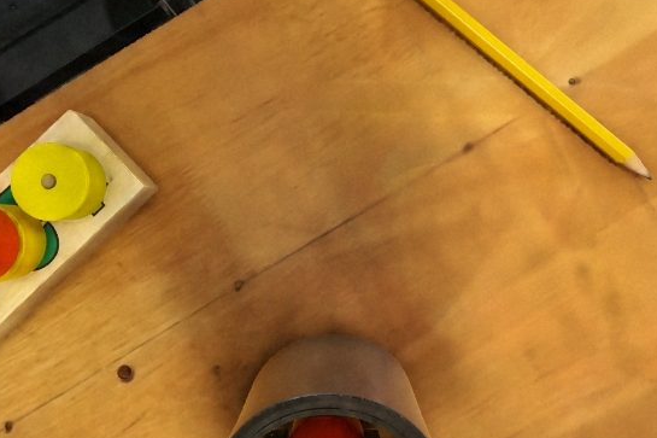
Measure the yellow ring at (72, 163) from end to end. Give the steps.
Actual span ≈ 3.5 cm
Edge pixels: (59, 143), (59, 220)
Span in pixels = 220 - 143 = 77 px
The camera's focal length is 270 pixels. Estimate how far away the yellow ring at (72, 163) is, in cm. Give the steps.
Distance = focal length * actual span / span in pixels = 270 * 3.5 / 77 = 12.3 cm
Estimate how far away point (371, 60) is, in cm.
14.6
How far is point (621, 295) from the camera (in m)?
0.146
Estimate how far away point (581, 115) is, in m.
0.138
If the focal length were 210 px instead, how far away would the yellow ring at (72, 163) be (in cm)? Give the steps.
Distance = focal length * actual span / span in pixels = 210 * 3.5 / 77 = 9.5 cm
